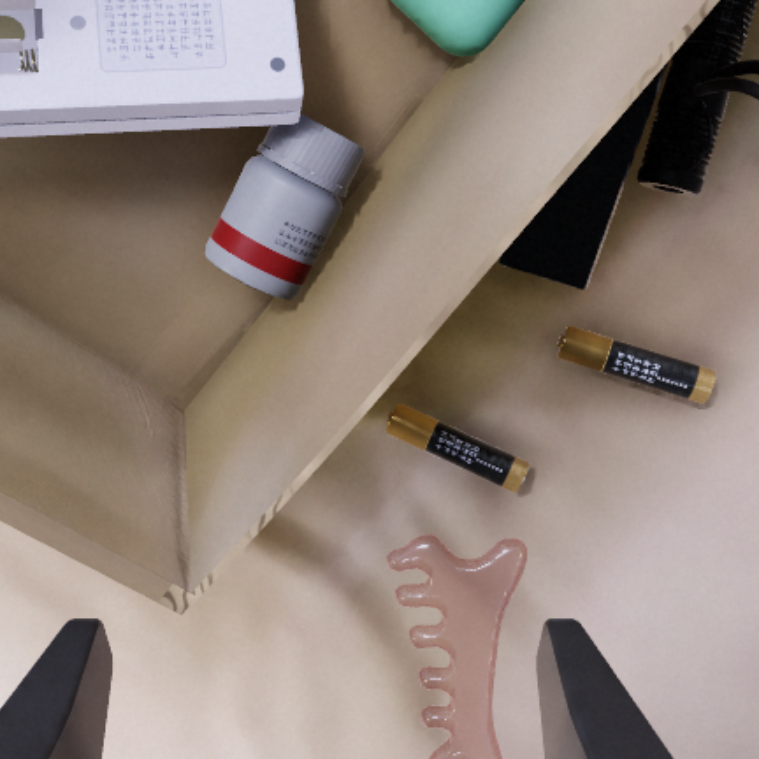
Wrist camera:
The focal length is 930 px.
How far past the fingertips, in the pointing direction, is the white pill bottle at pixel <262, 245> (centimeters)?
14.7 centimeters

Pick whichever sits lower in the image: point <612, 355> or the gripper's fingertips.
The gripper's fingertips

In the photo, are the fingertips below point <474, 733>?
No

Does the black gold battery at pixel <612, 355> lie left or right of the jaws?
Right

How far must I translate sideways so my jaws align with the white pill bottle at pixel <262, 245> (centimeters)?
Left: 2.1 centimeters

